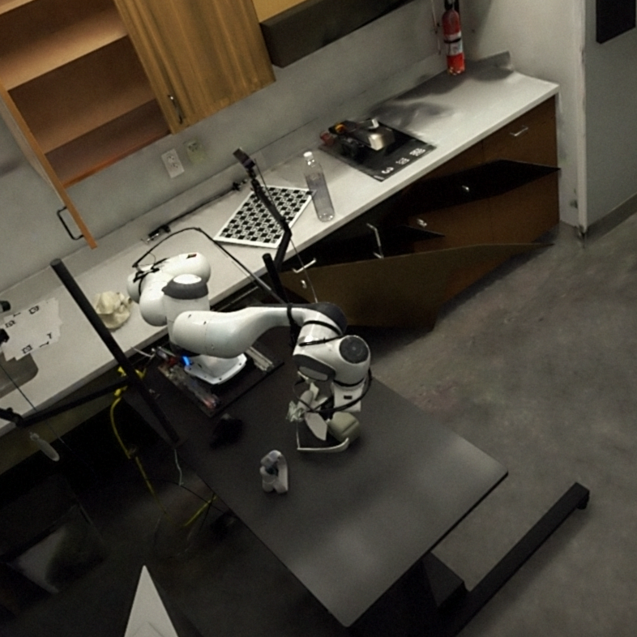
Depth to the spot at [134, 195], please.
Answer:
approximately 9.8 feet
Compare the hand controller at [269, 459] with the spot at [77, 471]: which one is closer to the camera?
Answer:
the hand controller at [269, 459]
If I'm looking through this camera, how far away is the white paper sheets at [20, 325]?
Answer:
approximately 9.3 feet
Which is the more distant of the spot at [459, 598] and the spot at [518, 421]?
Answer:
the spot at [518, 421]
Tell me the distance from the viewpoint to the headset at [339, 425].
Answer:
approximately 6.5 feet
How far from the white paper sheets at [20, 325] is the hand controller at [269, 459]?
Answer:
approximately 4.8 feet
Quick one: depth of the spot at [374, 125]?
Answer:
approximately 9.7 feet
